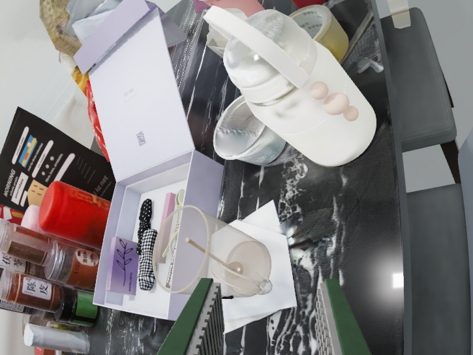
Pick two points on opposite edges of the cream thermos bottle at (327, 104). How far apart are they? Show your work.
Actual size ≈ 8.7 cm
Opposite edges: (285, 140), (354, 82)
Size in the image = √((354 - 285)² + (140 - 82)²) = 90 px
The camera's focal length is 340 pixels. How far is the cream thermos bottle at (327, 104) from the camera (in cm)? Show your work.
Depth = focal length · actual size / size in the image = 340 · 8.7 / 90 = 32.9 cm
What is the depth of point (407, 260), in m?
0.306
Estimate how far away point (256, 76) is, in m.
0.260
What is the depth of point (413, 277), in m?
0.555
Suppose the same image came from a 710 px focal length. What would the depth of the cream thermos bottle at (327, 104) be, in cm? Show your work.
Depth = focal length · actual size / size in the image = 710 · 8.7 / 90 = 68.6 cm
